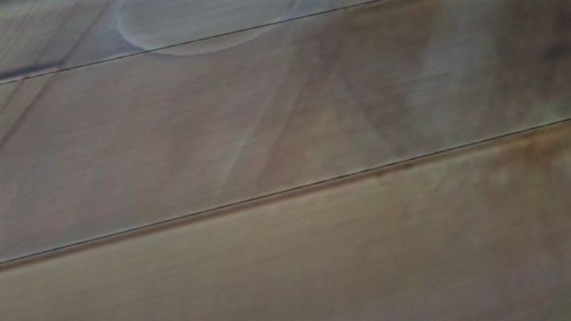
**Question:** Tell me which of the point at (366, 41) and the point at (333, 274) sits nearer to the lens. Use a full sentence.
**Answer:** Between the point at (333, 274) and the point at (366, 41), the nearer to the camera turns out to be the point at (333, 274).

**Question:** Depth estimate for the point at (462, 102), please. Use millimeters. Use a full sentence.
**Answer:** The camera is separated from the point at (462, 102) by 196 millimetres.

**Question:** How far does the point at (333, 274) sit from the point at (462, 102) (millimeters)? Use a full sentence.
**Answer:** The point at (462, 102) and the point at (333, 274) are 76 millimetres apart.

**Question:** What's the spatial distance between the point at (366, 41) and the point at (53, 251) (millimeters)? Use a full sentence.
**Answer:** In the real scene, the point at (366, 41) and the point at (53, 251) are separated by 128 millimetres, point to point.

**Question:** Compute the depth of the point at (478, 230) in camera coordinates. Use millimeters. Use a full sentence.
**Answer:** The z-distance from the camera to the point at (478, 230) is 158 millimetres.

